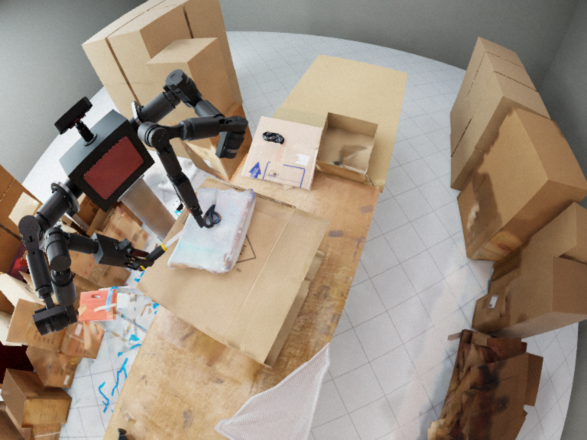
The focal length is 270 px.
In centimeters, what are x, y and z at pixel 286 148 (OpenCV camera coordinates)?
(-4.2, -41.0, 153.7)

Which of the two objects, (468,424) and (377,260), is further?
(377,260)

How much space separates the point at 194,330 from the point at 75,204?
763 mm

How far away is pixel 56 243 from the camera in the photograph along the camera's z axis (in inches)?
18.92

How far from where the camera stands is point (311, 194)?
4.837 ft

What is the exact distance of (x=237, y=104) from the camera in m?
2.232

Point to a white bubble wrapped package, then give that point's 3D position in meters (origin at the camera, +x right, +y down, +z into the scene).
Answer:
[189, 251], at (-0.379, 0.116, 0.950)

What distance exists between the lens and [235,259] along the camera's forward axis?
3.154 feet

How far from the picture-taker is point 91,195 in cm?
87.4

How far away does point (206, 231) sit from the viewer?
969 millimetres

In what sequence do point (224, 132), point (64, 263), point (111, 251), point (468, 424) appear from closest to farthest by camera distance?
point (64, 263) < point (111, 251) < point (224, 132) < point (468, 424)

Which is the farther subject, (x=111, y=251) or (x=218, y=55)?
(x=218, y=55)

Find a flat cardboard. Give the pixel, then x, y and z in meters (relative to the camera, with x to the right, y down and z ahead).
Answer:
[258,164], at (-0.201, -0.320, 1.553)

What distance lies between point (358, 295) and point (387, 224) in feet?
2.281

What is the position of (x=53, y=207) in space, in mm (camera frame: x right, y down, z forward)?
(-895, -47, 744)

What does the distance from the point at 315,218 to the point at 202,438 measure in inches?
43.53

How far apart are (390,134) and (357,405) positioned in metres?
1.924

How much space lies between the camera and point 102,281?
1.895 meters

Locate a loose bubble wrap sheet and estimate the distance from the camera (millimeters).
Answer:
(287, 417), 942 millimeters

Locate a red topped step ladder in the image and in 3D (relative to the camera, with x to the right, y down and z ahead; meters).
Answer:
[105, 293], at (-1.300, 0.509, 1.536)

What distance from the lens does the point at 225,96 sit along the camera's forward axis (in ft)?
6.881
